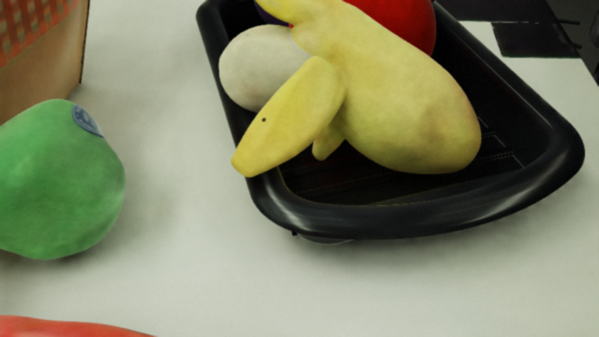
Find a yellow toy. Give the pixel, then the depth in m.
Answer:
(337,76), 0.231 m

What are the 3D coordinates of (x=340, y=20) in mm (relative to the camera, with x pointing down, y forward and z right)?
(-64, 237, 18)

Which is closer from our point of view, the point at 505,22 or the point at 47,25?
the point at 47,25

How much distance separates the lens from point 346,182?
0.268 metres

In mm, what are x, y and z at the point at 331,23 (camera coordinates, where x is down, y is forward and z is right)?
(-63, 236, 14)

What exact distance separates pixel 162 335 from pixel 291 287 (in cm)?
5.4

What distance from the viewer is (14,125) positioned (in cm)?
22.0

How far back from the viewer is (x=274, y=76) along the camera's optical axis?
243 millimetres

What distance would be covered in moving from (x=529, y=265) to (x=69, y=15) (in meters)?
0.266

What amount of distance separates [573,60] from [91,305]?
0.320 meters

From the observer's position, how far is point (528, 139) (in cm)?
26.8

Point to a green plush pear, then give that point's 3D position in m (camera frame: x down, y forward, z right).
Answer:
(48, 200), at (0.012, 0.211, -0.096)

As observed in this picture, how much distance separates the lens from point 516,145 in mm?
278

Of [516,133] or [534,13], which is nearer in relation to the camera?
[516,133]

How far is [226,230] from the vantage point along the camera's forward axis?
252mm

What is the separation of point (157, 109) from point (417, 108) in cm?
16.5

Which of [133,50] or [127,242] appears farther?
[133,50]

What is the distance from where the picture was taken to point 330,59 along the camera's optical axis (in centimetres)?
23.5

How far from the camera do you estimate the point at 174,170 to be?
0.284 meters
